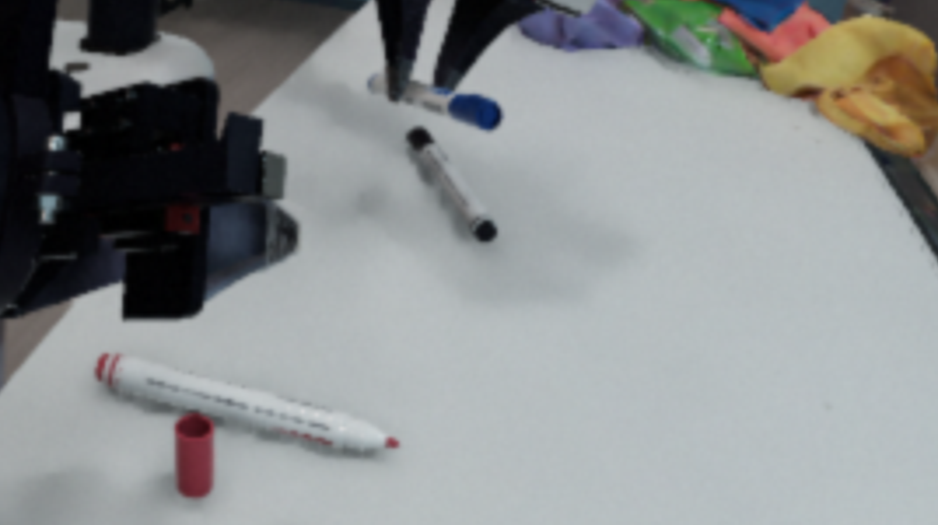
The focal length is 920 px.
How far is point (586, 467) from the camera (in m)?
0.404
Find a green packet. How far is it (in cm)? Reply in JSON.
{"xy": [691, 36], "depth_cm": 94.2}
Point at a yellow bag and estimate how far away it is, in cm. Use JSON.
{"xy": [897, 96], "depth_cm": 93.6}
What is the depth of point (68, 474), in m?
0.340
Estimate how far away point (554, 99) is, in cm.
78.5
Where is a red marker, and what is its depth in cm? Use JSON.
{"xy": [232, 407], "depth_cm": 37.3}
